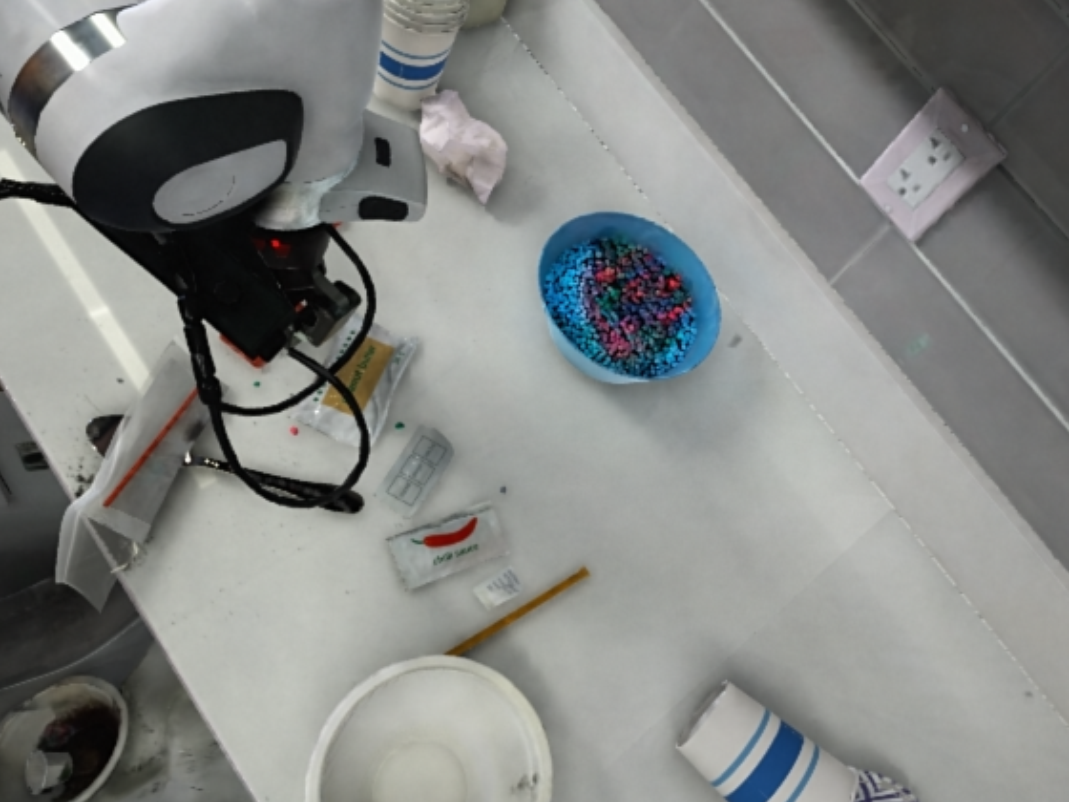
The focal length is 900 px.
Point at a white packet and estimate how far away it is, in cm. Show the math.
Position in the image: (461, 543)
Endpoints: (397, 564), (500, 526)
Size in the image = √((500 - 397)² + (564 - 526)²) = 110 px
True size ≈ 8.7 cm
Distance = focal length × true size / size in the image = 900 × 8.7 / 110 = 71.2 cm
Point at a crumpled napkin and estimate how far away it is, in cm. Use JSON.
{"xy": [455, 140], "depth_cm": 81.4}
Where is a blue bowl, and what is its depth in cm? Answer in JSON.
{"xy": [695, 270], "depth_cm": 85.1}
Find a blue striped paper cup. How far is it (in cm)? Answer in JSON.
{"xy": [774, 789], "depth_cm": 63.8}
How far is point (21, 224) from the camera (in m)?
0.698
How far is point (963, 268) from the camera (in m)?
0.730
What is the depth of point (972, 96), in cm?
66.2
